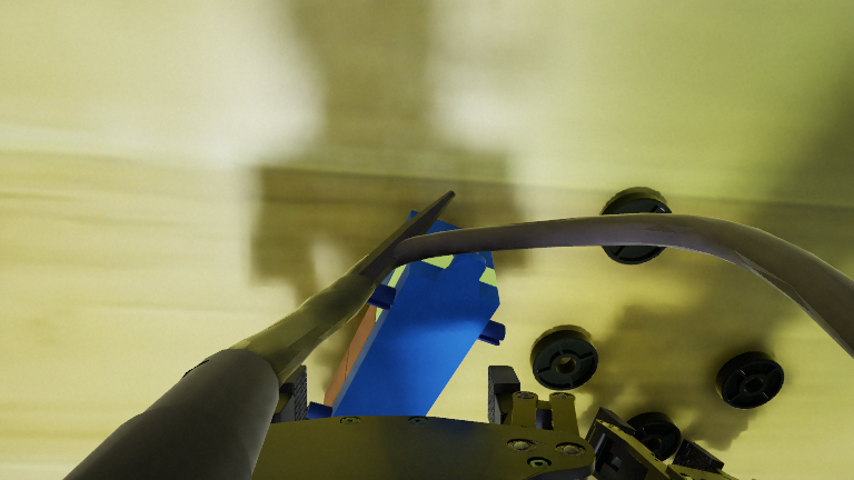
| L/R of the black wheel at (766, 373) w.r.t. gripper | right |
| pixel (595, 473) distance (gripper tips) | 8 cm |
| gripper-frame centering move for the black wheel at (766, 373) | right: 15 cm / down: 1 cm |
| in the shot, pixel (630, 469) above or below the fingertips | below |
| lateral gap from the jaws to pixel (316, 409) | left: 3 cm |
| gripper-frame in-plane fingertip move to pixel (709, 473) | right: 11 cm / down: 3 cm |
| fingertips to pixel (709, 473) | 11 cm |
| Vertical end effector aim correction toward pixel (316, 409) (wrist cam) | down |
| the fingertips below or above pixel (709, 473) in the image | above |
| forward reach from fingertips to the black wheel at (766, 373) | 6 cm |
